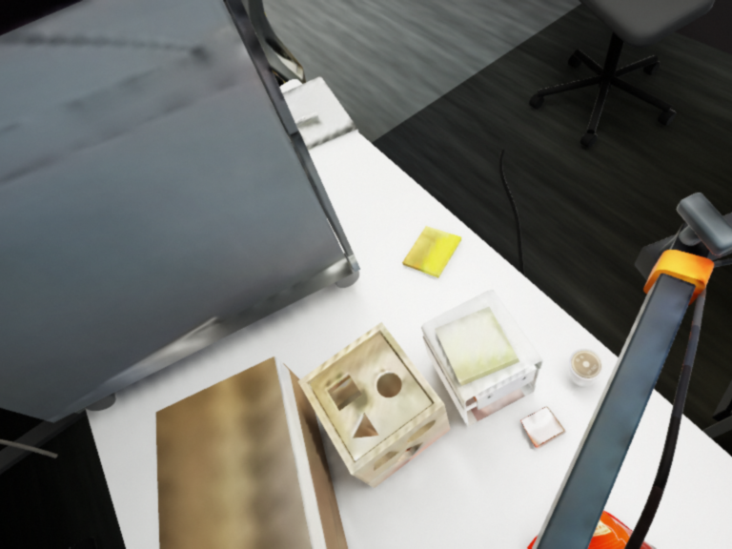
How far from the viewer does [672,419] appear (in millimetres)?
180

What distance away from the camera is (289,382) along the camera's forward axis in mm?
629

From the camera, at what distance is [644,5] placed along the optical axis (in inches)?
53.27

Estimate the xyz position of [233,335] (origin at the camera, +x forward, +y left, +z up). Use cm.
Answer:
(83.7, 24.6, -11.4)

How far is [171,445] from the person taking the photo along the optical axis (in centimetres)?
61.5

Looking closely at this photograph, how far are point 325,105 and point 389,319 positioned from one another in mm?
610

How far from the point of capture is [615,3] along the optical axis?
1.387m

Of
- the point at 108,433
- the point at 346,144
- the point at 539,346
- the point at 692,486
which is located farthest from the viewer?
the point at 346,144

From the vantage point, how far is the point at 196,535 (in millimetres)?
547

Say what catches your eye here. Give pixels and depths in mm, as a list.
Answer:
- wooden shape sorter cube [396,451]: 579 mm
- yellow block [429,248]: 826 mm
- small tapered container [586,367]: 627 mm
- office chair [643,26]: 1307 mm

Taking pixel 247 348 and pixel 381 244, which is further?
pixel 381 244

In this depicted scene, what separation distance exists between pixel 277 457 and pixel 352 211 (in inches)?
20.42

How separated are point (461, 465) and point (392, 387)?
153mm

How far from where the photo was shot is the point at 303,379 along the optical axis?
1.995 ft

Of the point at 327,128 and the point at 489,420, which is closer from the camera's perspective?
the point at 489,420

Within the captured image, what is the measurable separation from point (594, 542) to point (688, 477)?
18.1cm

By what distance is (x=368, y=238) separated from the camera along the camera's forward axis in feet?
2.899

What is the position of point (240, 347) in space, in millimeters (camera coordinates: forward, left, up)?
(821, 228, -133)
